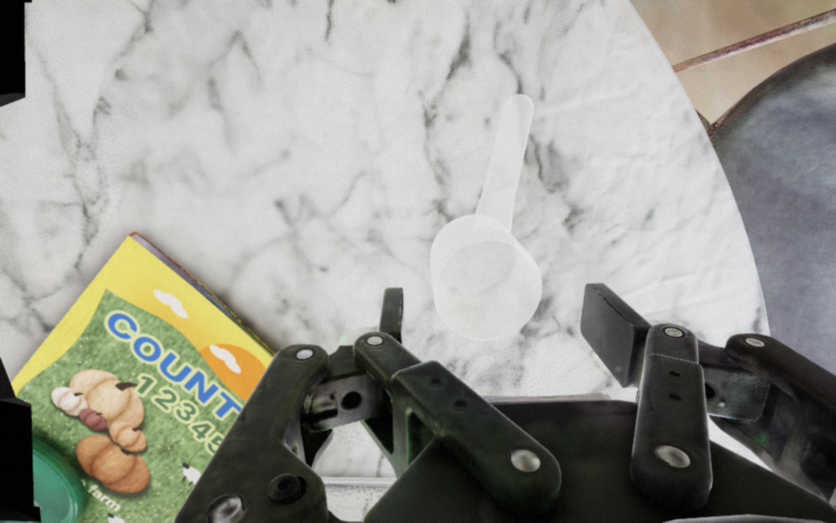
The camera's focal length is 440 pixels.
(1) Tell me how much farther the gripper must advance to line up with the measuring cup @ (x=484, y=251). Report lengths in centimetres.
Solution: That'd be 5.7 centimetres.
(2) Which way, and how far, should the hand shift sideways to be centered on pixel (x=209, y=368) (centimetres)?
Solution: About 14.0 centimetres to the left.
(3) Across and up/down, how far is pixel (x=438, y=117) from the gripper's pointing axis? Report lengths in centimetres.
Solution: It's 1.7 centimetres to the left and 6.7 centimetres up in the gripper's frame.
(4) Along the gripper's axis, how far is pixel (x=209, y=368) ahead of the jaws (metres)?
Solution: Pixel (x=209, y=368) is 0.047 metres ahead.
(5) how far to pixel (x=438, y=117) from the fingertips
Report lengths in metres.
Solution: 0.091 metres from the fingertips.
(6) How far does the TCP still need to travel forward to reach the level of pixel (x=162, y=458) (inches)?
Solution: 1.8 inches ahead.
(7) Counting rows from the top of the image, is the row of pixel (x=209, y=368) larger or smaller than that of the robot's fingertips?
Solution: The row number is larger for pixel (x=209, y=368).
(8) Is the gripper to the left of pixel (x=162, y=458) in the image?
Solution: no
